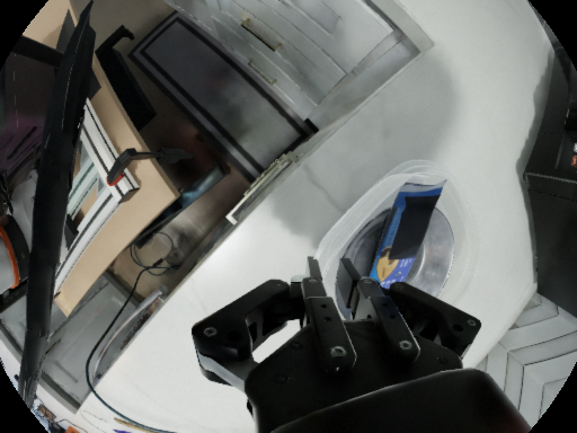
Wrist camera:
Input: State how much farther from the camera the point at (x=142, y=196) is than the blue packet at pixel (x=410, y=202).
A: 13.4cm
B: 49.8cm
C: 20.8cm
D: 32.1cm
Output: C
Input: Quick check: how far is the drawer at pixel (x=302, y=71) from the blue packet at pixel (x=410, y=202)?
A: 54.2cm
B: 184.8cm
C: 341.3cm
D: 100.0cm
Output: A
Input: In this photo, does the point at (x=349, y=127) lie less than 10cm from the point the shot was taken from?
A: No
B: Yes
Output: A
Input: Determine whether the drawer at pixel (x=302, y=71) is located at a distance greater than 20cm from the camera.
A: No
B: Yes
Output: B
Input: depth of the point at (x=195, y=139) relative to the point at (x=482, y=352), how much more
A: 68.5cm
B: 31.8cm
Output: A
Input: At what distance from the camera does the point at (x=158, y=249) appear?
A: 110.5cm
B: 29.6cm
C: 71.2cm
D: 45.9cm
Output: A
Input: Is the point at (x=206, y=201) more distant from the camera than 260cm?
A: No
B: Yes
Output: A
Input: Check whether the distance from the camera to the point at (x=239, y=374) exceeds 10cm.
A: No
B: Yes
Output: A
